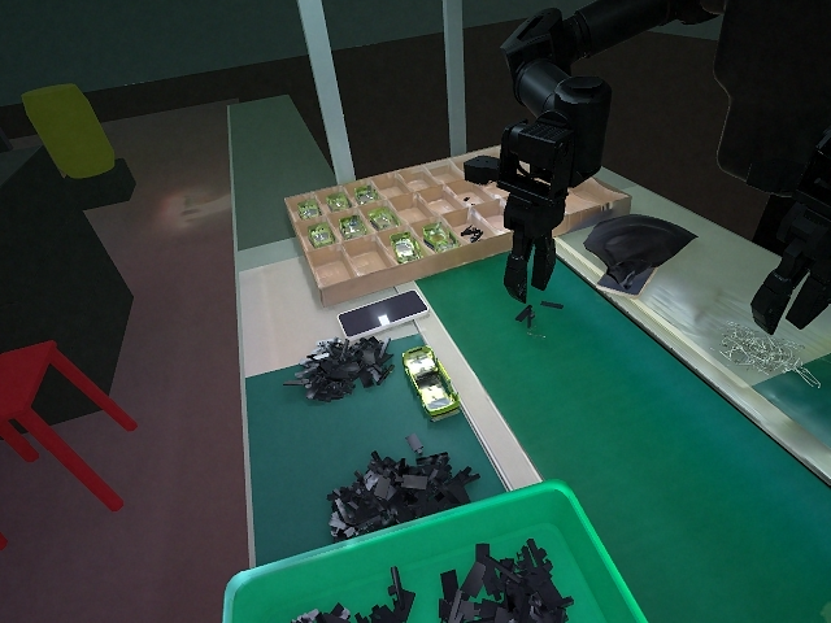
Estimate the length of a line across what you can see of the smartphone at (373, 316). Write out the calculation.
Physical size ≈ 15.9 cm
Edge pixels: (341, 328), (423, 300)
Apparent size = √((423 - 341)² + (328 - 300)²) = 87 px
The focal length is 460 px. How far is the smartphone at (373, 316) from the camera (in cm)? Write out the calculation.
Depth = focal length · physical size / apparent size = 460 · 15.9 / 87 = 84.1 cm
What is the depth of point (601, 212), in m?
1.016
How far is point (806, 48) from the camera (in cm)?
64.2
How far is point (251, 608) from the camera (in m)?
0.460
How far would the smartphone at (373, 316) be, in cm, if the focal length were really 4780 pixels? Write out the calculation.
Depth = focal length · physical size / apparent size = 4780 · 15.9 / 87 = 873.6 cm
